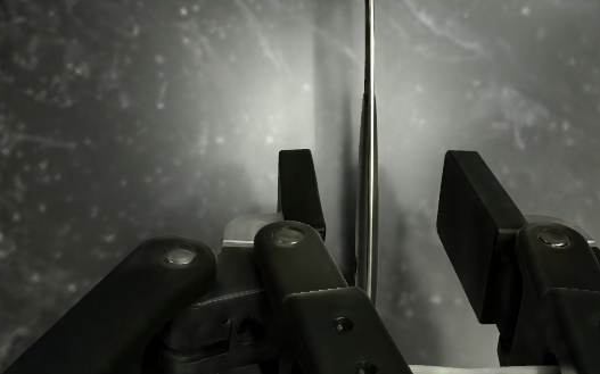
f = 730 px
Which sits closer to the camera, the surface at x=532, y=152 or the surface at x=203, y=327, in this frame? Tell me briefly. The surface at x=203, y=327 is closest.
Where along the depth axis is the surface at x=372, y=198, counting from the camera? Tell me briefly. 0.175 m.
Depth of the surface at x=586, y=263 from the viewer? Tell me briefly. About 0.122 m.
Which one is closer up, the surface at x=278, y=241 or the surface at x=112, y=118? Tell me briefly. I'd say the surface at x=278, y=241.
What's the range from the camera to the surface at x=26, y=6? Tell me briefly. Depth: 0.194 m.
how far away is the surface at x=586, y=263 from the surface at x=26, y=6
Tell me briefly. My estimate is 0.154 m.
